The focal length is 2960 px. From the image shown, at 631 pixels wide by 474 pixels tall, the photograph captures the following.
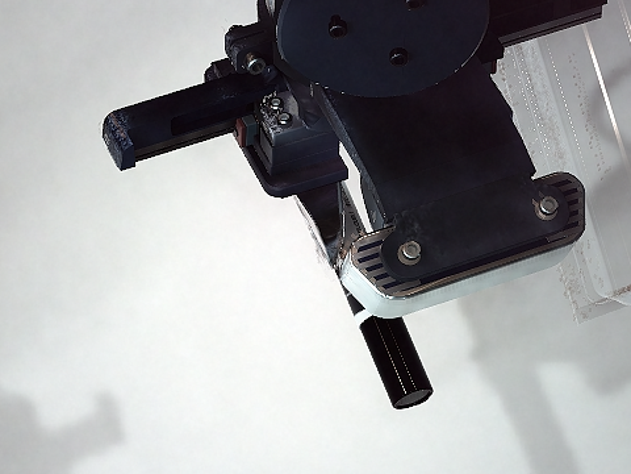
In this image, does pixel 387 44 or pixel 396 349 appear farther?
pixel 396 349

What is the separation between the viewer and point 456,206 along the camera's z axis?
0.895 m

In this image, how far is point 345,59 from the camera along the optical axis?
32.95 inches

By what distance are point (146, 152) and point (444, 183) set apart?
0.102 meters

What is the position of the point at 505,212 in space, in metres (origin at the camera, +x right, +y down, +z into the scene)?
(0.058, -0.007, 0.897)

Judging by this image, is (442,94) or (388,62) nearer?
(388,62)

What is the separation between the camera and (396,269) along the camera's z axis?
34.85 inches

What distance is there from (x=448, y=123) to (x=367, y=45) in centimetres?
8.1

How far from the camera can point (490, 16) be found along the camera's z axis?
3.156ft

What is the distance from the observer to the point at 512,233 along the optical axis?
35.23 inches

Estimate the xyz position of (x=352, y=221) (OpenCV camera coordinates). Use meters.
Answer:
(0.013, -0.005, 1.025)

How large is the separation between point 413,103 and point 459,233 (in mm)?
46

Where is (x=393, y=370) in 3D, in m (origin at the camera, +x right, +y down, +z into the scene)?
(0.027, 0.045, 1.004)

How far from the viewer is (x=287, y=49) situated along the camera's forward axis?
83.3cm

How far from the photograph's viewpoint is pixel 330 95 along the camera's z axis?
912 millimetres

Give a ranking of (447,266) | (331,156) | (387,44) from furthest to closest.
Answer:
1. (331,156)
2. (447,266)
3. (387,44)

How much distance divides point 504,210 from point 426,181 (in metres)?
0.025

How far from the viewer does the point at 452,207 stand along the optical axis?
895 mm

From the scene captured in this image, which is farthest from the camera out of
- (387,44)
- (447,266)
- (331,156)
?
(331,156)

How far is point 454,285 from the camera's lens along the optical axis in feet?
2.934

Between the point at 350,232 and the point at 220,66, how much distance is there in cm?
9.7

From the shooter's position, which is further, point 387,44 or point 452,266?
point 452,266

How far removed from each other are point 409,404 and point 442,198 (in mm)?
136
